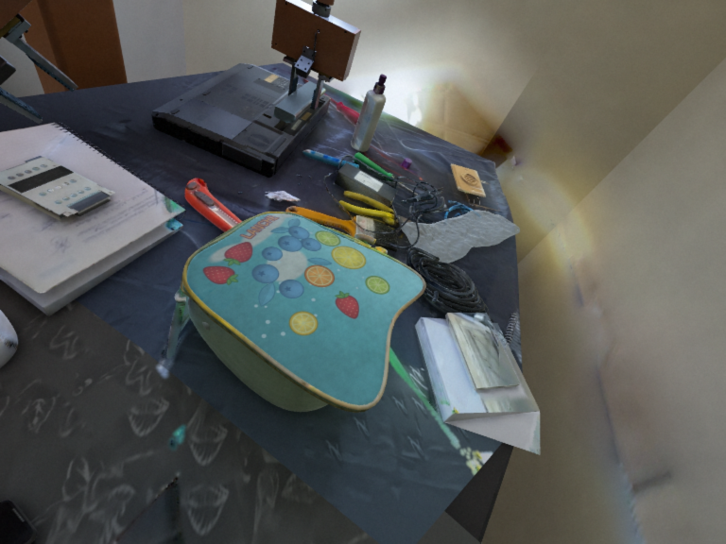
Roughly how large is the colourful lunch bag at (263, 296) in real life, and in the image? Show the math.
True size ≈ 21.7 cm
Opposite edges: (184, 265), (389, 347)
Size in pixels = √((389 - 184)² + (347 - 265)²) = 221 px
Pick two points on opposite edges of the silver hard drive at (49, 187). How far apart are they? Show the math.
True size ≈ 11.5 cm
Opposite edges: (11, 168), (93, 209)
Size in pixels = √((93 - 11)² + (209 - 168)²) = 92 px
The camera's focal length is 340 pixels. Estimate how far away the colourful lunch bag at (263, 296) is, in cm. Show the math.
Distance = focal length · true size / size in pixels = 340 · 21.7 / 221 = 33.4 cm
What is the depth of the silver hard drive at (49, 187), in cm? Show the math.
Distance = focal length · true size / size in pixels = 340 · 11.5 / 92 = 42.5 cm
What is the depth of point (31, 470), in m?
0.31
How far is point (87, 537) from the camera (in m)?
0.29
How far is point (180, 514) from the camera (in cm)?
32.1
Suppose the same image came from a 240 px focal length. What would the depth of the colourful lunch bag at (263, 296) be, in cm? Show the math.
Distance = focal length · true size / size in pixels = 240 · 21.7 / 221 = 23.6 cm
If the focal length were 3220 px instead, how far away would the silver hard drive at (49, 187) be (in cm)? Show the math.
Distance = focal length · true size / size in pixels = 3220 · 11.5 / 92 = 402.5 cm
